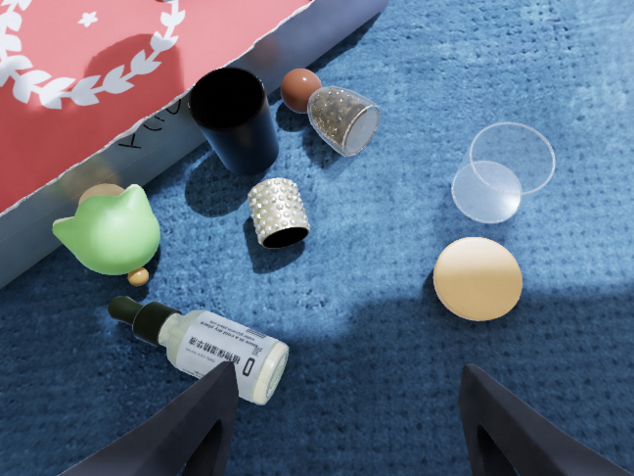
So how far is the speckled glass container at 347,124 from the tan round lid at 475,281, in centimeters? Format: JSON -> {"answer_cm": 9.5}
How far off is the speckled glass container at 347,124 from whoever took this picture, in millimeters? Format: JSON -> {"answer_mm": 188}
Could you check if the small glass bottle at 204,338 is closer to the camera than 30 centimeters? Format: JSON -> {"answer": true}
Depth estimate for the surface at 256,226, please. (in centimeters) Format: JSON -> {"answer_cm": 18.3}
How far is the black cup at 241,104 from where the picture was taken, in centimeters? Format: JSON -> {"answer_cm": 20.8}
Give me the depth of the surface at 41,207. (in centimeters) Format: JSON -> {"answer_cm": 18.3}
